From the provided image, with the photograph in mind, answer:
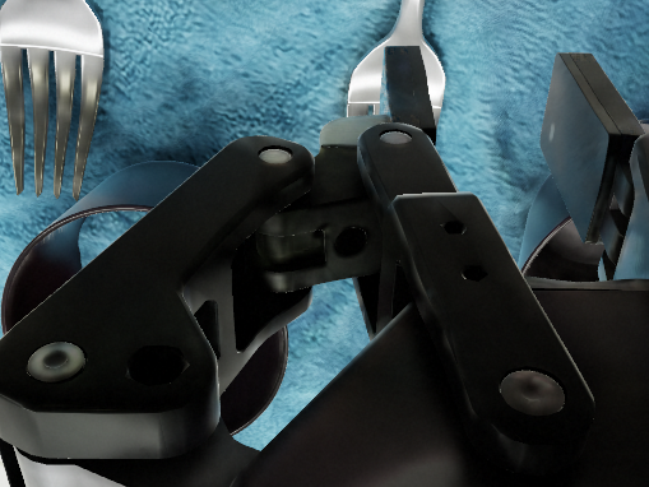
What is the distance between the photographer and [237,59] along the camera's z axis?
24.9 centimetres

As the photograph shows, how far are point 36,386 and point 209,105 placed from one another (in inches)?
7.40

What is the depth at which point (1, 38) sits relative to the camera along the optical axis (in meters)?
0.245

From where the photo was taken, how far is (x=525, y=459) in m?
0.073

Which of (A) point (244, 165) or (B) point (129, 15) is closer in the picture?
(A) point (244, 165)

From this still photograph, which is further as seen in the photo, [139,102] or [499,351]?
[139,102]

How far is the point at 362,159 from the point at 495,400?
0.053 m

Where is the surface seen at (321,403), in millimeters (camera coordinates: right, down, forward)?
(0, 16, 84)

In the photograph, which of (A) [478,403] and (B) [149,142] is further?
(B) [149,142]

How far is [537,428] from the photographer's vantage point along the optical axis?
72mm

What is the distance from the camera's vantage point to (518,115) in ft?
0.852

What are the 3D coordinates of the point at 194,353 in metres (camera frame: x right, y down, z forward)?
(-0.013, 0.011, 0.085)

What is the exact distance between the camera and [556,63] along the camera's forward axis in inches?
6.36

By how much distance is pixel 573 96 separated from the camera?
5.92 inches

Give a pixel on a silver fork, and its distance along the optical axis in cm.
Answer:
(31, 26), 24.4 cm

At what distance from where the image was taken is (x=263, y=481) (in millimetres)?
75

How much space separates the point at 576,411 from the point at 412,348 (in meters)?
0.021

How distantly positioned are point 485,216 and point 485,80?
15.9 centimetres
